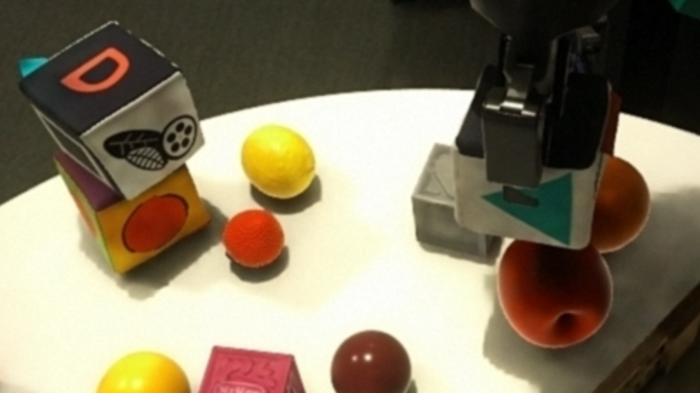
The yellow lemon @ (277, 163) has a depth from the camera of 0.702 m.
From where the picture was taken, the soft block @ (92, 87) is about 0.609 m away.
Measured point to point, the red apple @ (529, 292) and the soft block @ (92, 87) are 0.310 m apart.
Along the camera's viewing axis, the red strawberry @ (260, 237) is 0.668 m out.
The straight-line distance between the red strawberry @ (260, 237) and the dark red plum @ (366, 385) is 0.143 m.
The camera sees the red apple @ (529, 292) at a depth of 0.584 m.
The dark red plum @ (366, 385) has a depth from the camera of 0.582 m.
